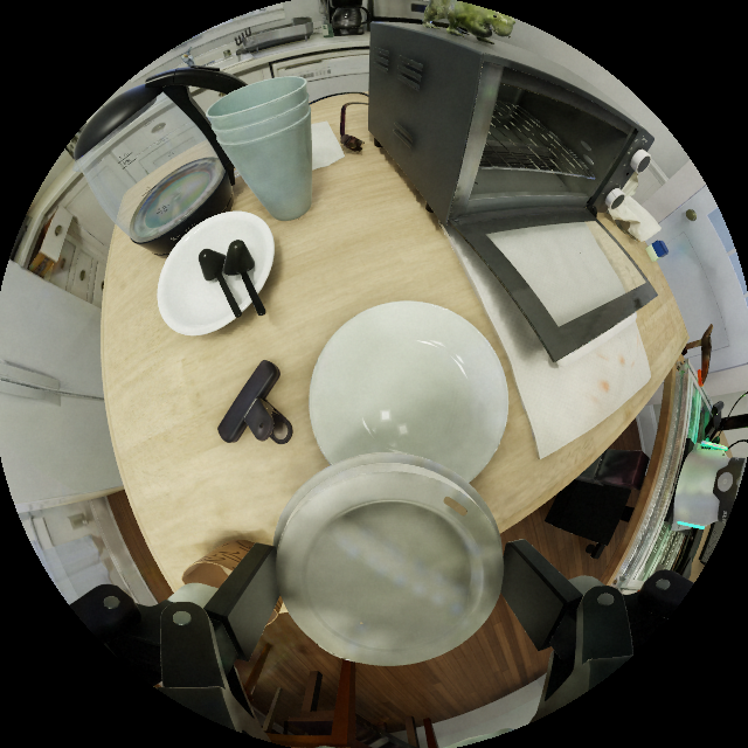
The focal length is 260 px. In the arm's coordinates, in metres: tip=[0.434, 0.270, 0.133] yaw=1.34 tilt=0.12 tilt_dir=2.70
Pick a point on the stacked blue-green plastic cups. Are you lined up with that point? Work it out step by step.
Stacked blue-green plastic cups: pixel (281, 164)
Where the gripper would land: (378, 481)
Gap right in the picture: about -0.087 m
Gap up in the picture: about 0.265 m
Picture right, in the arm's axes = (cos(yaw), sin(yaw)) = (cos(1.34), sin(1.34)) = (0.229, 0.973)
Picture up, in the arm's axes = (-sin(yaw), cos(yaw)) = (-0.973, 0.229)
Move = gap right * picture right + gap up * picture up = -0.087 * (0.229, 0.973) + 0.265 * (-0.973, 0.229) = (-0.278, -0.024) m
Goal = tip + move = (0.434, 0.270) + (-0.278, -0.024) = (0.156, 0.246) m
Length of the move = sqrt((-0.278)^2 + (-0.024)^2) = 0.279 m
Lined up (within 0.02 m)? 0.279 >= 0.02, so no
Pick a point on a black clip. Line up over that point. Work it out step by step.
Black clip: pixel (267, 418)
Where the gripper would land: (378, 481)
Gap right in the picture: about -0.088 m
Gap up in the picture: about 0.051 m
Picture right, in the arm's axes = (cos(yaw), sin(yaw)) = (cos(1.34), sin(1.34)) = (0.229, 0.973)
Picture up, in the arm's axes = (-sin(yaw), cos(yaw)) = (-0.973, 0.229)
Move = gap right * picture right + gap up * picture up = -0.088 * (0.229, 0.973) + 0.051 * (-0.973, 0.229) = (-0.070, -0.074) m
Goal = tip + move = (0.434, 0.270) + (-0.070, -0.074) = (0.364, 0.196) m
Length of the move = sqrt((-0.070)^2 + (-0.074)^2) = 0.102 m
Lined up to begin with (within 0.02 m)? 0.102 >= 0.02, so no
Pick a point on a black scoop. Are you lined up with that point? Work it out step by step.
Black scoop: pixel (233, 265)
Where the gripper would land: (378, 481)
Gap right in the picture: about -0.141 m
Gap up in the picture: about 0.193 m
Picture right, in the arm's axes = (cos(yaw), sin(yaw)) = (cos(1.34), sin(1.34)) = (0.229, 0.973)
Picture up, in the arm's axes = (-sin(yaw), cos(yaw)) = (-0.973, 0.229)
Move = gap right * picture right + gap up * picture up = -0.141 * (0.229, 0.973) + 0.193 * (-0.973, 0.229) = (-0.220, -0.093) m
Goal = tip + move = (0.434, 0.270) + (-0.220, -0.093) = (0.214, 0.177) m
Length of the move = sqrt((-0.220)^2 + (-0.093)^2) = 0.239 m
Lined up (within 0.02 m)? 0.239 >= 0.02, so no
